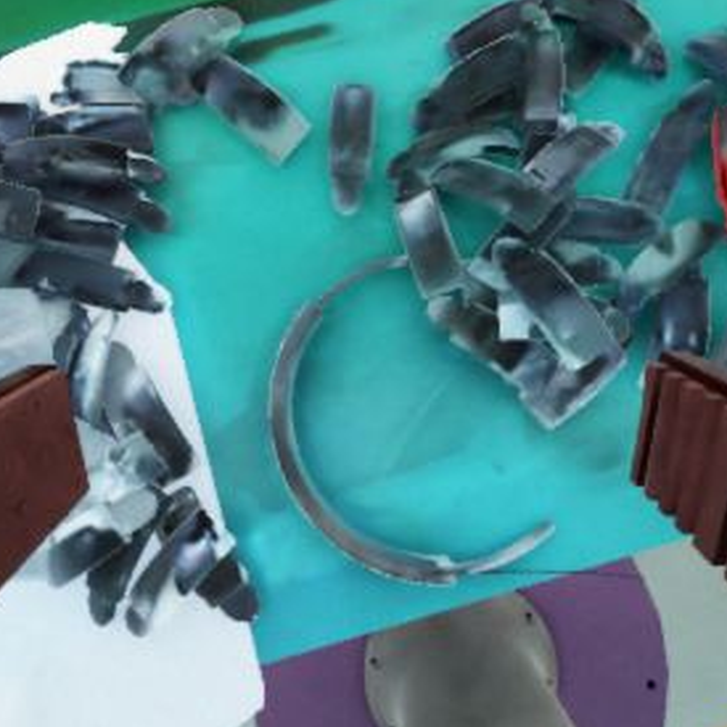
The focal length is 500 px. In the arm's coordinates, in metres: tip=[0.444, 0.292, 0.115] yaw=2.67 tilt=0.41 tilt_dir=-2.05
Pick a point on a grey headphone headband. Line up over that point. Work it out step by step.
Grey headphone headband: pixel (305, 318)
Going straight down, the gripper lands at: (359, 410)
Offset right in the picture ≈ -0.026 m
Offset up in the picture ≈ 0.047 m
Picture right, in the arm's axes = (cos(yaw), sin(yaw)) = (cos(2.67), sin(2.67)) = (-0.891, 0.454)
Picture up, in the arm's axes = (-sin(yaw), cos(yaw)) = (-0.454, -0.891)
Move = offset right × picture right + offset up × picture up = -0.026 × (-0.891, 0.454) + 0.047 × (-0.454, -0.891) = (0.002, -0.054) m
Goal = tip + move = (0.444, 0.292) + (0.002, -0.054) = (0.446, 0.238) m
Length of the move = √(0.002² + (-0.054)²) = 0.054 m
Lined up to begin with (within 0.02 m)? 0.054 ≥ 0.02, so no
